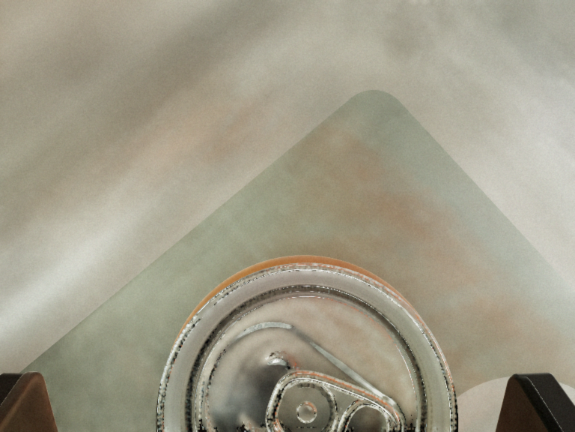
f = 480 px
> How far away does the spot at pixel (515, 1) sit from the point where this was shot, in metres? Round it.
approximately 0.17 m
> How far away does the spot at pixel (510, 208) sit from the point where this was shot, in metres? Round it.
approximately 0.19 m
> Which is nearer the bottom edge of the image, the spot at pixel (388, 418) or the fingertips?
the spot at pixel (388, 418)
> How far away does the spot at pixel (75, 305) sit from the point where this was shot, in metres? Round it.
approximately 0.19 m
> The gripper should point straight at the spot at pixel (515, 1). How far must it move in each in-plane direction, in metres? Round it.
right 0.08 m, up 0.07 m
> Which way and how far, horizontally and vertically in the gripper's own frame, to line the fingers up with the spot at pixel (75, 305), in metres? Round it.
left 0.08 m, down 0.04 m
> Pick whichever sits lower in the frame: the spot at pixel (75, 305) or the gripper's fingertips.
the gripper's fingertips
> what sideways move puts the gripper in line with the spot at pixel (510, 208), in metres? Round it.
right 0.09 m
